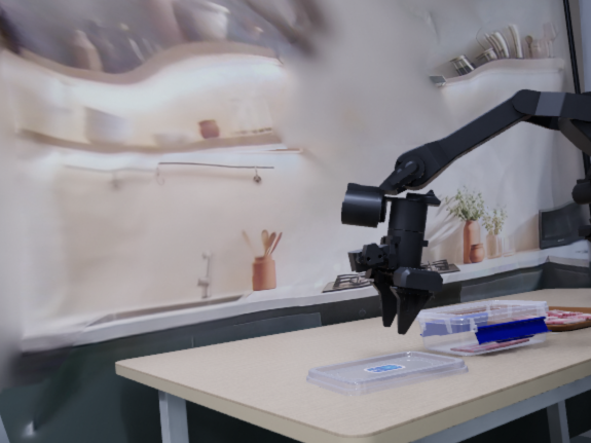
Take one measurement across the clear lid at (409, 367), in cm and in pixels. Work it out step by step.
Physical span ≈ 22.0 cm
Edges: (315, 385), (462, 358)
Apparent span = √((462 − 315)² + (385 − 358)²) = 149 px
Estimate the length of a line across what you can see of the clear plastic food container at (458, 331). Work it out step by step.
Physical span ≈ 21.5 cm
Edges: (422, 336), (548, 318)
Apparent span = √((548 − 422)² + (336 − 318)²) = 127 px
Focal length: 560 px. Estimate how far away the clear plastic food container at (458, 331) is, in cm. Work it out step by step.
Distance = focal length × physical span ÷ apparent span = 560 × 21.5 ÷ 127 = 94.8 cm
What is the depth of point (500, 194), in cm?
188.4
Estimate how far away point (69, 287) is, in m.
1.221
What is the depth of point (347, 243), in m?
1.605
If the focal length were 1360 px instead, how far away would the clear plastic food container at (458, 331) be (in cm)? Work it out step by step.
Distance = focal length × physical span ÷ apparent span = 1360 × 21.5 ÷ 127 = 230.2 cm
